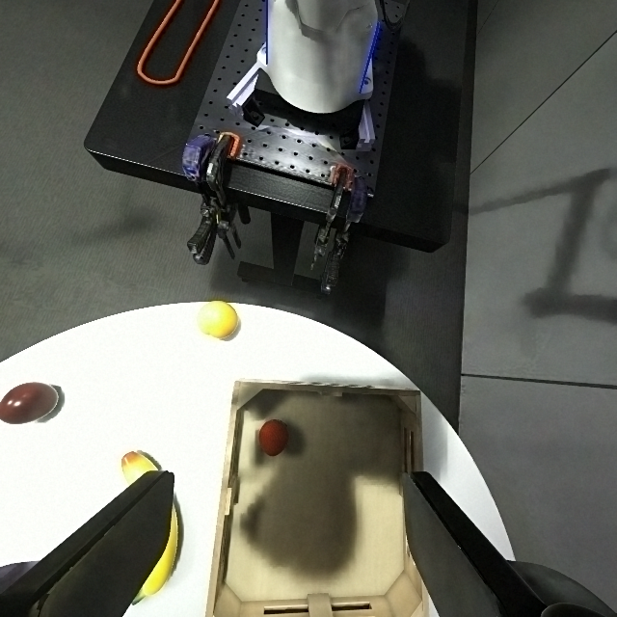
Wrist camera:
1. How should I move, left or right, to get my gripper in line with the orange yellow fruit?
left
2. Horizontal and vertical move so the jaws point at point column 232, row 315?
left: 0.111 metres; up: 0.080 metres
3. Which ways, and how much each, should the gripper shift so its fingertips land on point column 95, row 353?
left: 0.325 metres; up: 0.022 metres; forward: 0.291 metres
4. how much to nudge the hand left or right for the dark red plum
left: 0.365 metres
5. The red strawberry: nearer than 0.7 metres to the end effector's fingertips? (yes/no)
yes
6. Q: lateral offset of point column 247, row 433 from the end effector's fingertips.
left: 0.089 metres
7. In the tool frame, what's the up-or-down component of the offset to the orange yellow fruit from the tool axis?
up: 0.077 metres
